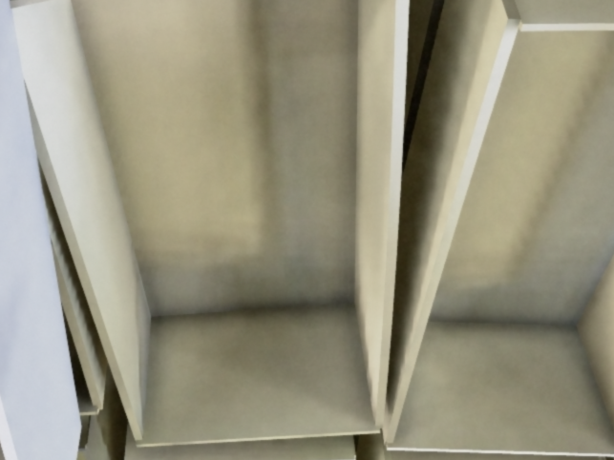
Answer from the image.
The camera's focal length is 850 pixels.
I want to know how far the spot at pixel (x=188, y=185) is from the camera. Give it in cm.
The camera is separated from the spot at pixel (x=188, y=185) by 25.7 centimeters.
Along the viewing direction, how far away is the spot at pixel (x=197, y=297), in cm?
The spot at pixel (x=197, y=297) lies at roughly 29.3 centimeters from the camera.
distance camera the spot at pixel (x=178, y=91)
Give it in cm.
The spot at pixel (x=178, y=91) is at a depth of 23.3 centimeters.
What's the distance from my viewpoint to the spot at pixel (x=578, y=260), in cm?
The camera's distance to the spot at pixel (x=578, y=260) comes out to 29.2 centimeters.
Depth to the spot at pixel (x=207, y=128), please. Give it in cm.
The spot at pixel (x=207, y=128) sits 24.2 centimeters from the camera.
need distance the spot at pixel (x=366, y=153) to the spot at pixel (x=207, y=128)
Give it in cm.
The vector from the spot at pixel (x=366, y=153) to the spot at pixel (x=207, y=128) has a length of 4.6 centimeters.
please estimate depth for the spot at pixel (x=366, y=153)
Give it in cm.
The distance from the camera to the spot at pixel (x=366, y=153) is 23.1 centimeters.
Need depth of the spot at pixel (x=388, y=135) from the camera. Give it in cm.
In camera coordinates, the spot at pixel (x=388, y=135) has a depth of 19.1 centimeters.
